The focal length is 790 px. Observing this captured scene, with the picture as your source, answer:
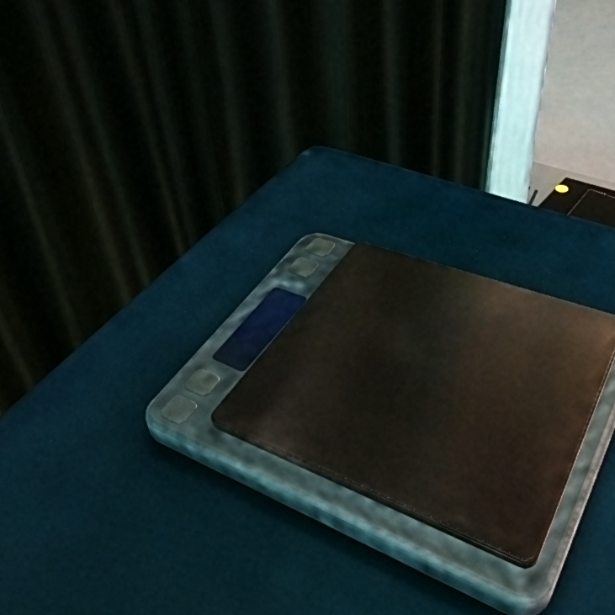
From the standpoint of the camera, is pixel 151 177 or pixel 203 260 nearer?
pixel 203 260

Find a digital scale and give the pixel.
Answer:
[422, 455]

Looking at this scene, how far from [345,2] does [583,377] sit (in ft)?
1.08

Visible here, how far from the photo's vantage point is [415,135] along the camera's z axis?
1.796ft

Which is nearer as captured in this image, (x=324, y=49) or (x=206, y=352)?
(x=206, y=352)

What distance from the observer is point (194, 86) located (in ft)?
1.71

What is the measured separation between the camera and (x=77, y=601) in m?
0.21

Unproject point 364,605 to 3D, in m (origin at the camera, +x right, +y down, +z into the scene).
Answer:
(0.015, 0.076, 0.207)

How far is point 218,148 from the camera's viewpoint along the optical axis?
553 millimetres

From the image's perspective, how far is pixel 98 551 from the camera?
0.22m

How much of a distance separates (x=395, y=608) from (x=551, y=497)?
49mm

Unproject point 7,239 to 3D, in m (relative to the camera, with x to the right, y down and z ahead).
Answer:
(-0.232, -0.053, 0.609)

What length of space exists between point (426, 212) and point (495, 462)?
0.14 m

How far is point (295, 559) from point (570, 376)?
0.10 metres

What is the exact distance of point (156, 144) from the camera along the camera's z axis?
0.55m

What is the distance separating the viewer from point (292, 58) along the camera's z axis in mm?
509

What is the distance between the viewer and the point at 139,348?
28.0 centimetres

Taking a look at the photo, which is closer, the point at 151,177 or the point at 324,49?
the point at 324,49
